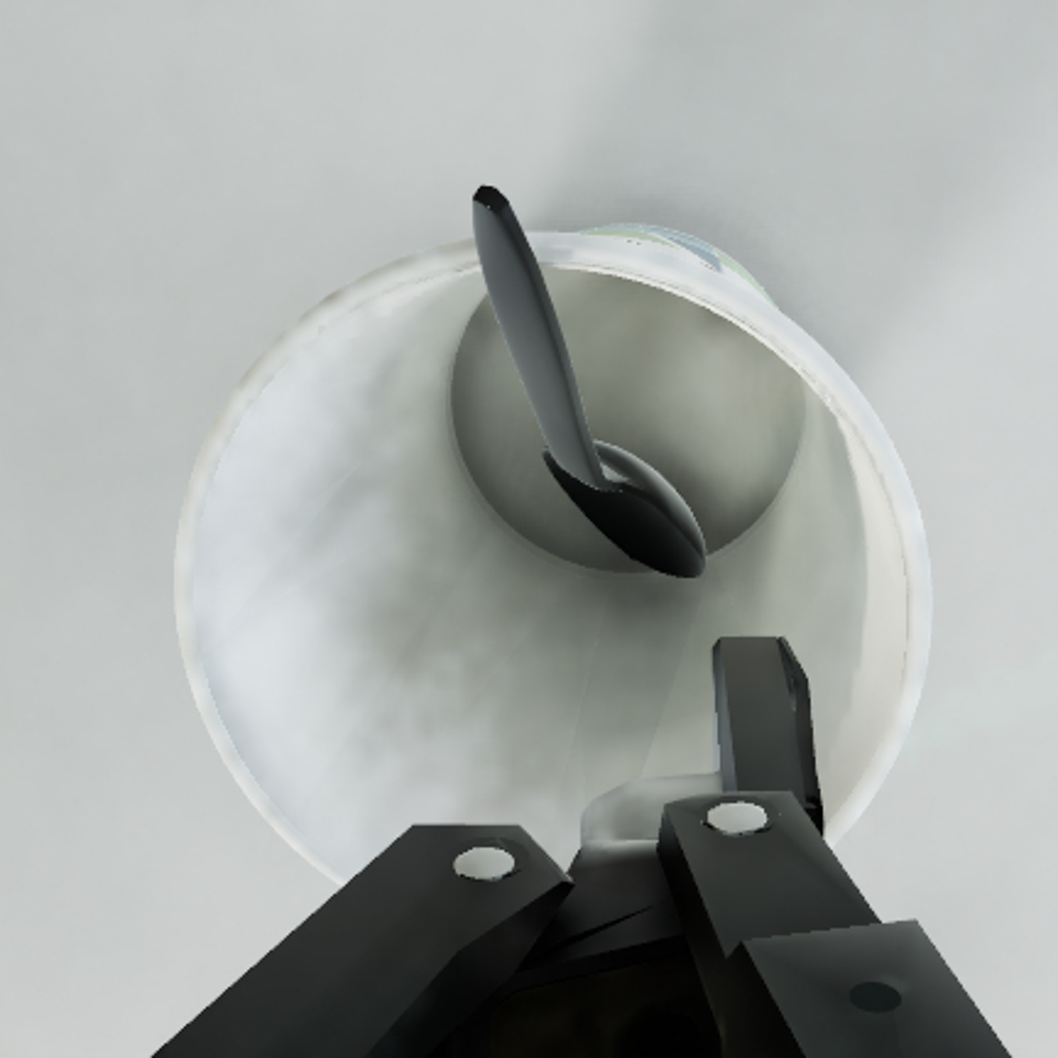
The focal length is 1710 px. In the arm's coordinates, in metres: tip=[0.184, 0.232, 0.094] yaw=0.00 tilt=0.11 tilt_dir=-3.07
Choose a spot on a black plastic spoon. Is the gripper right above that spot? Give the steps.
Black plastic spoon: at (557, 402)
Spot straight below the gripper: (925, 640)
Gap right in the picture ~ -0.045 m
Gap up in the picture ~ 0.021 m
Picture right, in the arm's axes = (cos(yaw), sin(yaw)) = (cos(0.00), sin(0.00)) = (1.000, 0.000)
Picture up, in the arm's axes = (-sin(yaw), cos(yaw)) = (0.000, 1.000)
Move = gap right * picture right + gap up * picture up = -0.045 * (1.000, 0.000) + 0.021 * (0.000, 1.000) = (-0.045, 0.021) m
Goal = tip + move = (0.184, 0.232) + (-0.045, 0.021) = (0.139, 0.253) m
Distance to move = sqrt((-0.045)**2 + 0.021**2) = 0.050 m
Lined up (within 0.02 m)? 0.050 >= 0.02, so no
